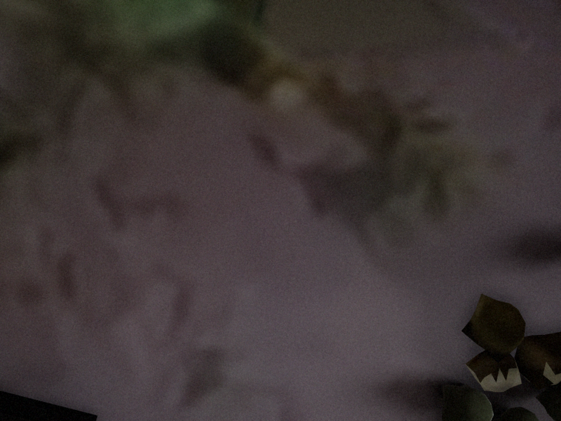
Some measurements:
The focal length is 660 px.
Operator: Can you tell how far the seed pod at (487, 331) is from the camera?
Robot: 6.7 inches.
Operator: Determine whether point (128, 368) is positioned at a distance of less than 10 inches from the camera. Yes or no?
Robot: Yes.
Operator: From the seed pod at (487, 331), how far is point (98, 390)?
Robot: 4.4 inches.
Operator: In this picture, how far from the camera is point (72, 319)?
Robot: 7.3 inches.
Operator: Tell me how far into the scene point (527, 46) sits, measured from the camera.
Robot: 6.0 inches.
Operator: distance camera point (216, 212)
Robot: 6.7 inches.
Operator: Please estimate how far point (119, 245) lies from point (128, 368).
Robot: 1.6 inches.
